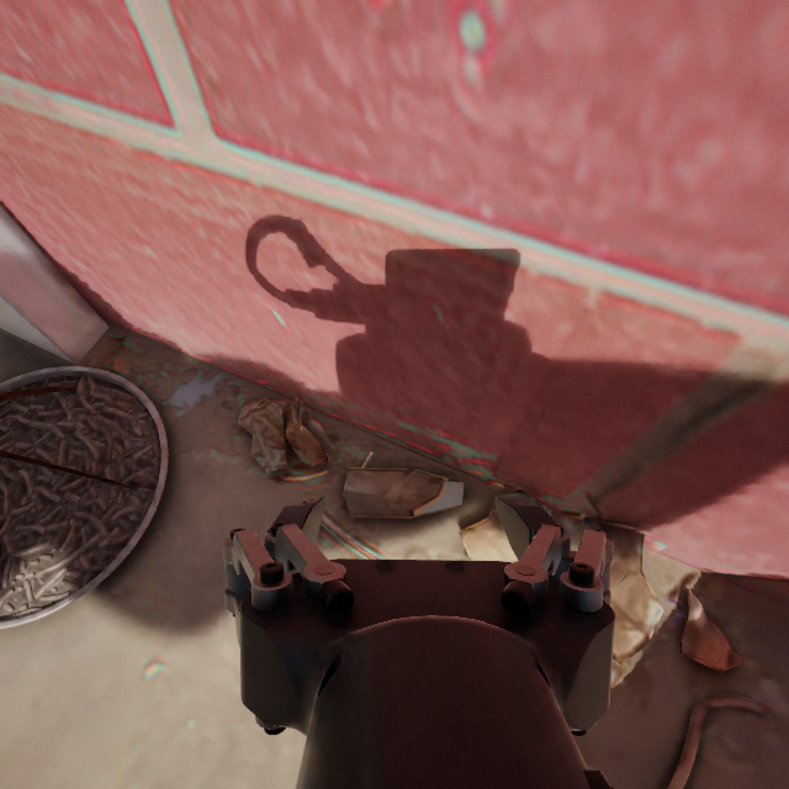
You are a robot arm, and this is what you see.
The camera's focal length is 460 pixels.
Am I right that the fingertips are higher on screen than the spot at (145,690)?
Yes.
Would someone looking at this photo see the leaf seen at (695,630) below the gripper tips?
Yes.
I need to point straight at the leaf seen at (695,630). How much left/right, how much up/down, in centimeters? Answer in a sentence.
Translate 15.4 cm right and 7.5 cm down.
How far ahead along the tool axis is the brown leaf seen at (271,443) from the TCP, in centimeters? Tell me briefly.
Something like 6.9 cm.
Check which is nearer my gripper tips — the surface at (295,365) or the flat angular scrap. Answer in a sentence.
The closer one is the flat angular scrap.
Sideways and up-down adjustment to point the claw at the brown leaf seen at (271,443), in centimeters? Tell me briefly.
Roughly 8.6 cm left and 1.5 cm up.
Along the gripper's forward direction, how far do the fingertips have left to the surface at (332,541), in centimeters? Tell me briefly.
Still 4.3 cm.
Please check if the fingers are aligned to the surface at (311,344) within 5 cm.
no
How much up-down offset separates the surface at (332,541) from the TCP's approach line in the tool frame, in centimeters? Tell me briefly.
4.0 cm down relative to the gripper axis.
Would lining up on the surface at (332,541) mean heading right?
no
